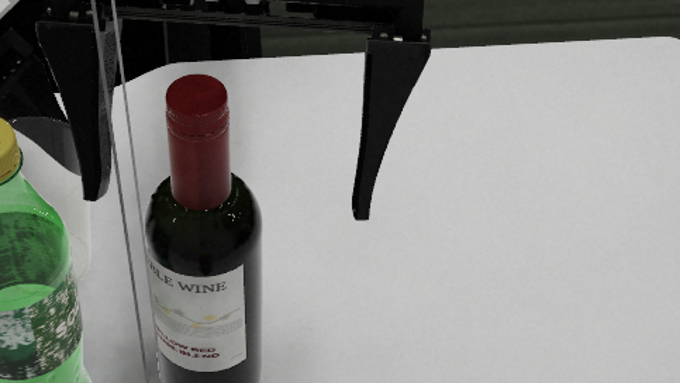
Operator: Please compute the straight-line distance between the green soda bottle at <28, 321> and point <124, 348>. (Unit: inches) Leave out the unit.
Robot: 7
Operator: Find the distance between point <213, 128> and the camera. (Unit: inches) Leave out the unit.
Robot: 25
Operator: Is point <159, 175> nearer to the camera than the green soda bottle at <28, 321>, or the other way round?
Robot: green soda bottle at <28, 321>
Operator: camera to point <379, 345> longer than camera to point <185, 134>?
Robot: Yes
